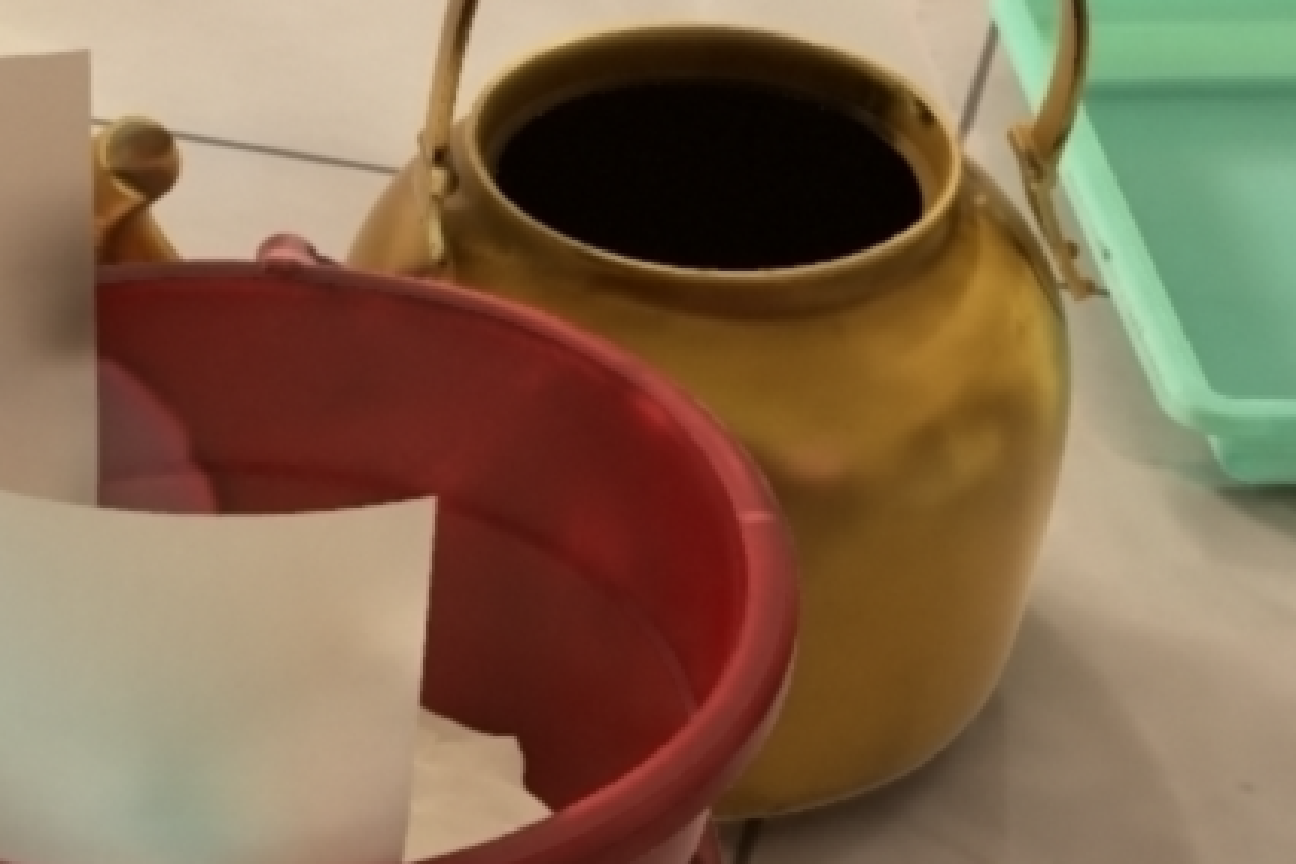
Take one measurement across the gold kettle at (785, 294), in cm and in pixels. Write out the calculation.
Real size ≈ 18.6 cm
Endpoints: (369, 210), (1070, 352)
Size in the image = sqrt((1070 - 369)^2 + (352 - 210)^2) = 715 px
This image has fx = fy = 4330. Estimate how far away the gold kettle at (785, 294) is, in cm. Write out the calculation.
Depth = focal length * real size / size in the image = 4330 * 18.6 / 715 = 112.6 cm
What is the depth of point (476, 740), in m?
1.021
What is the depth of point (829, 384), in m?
1.073
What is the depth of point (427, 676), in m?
1.053
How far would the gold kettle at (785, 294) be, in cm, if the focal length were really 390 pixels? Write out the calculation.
Depth = focal length * real size / size in the image = 390 * 18.6 / 715 = 10.1 cm
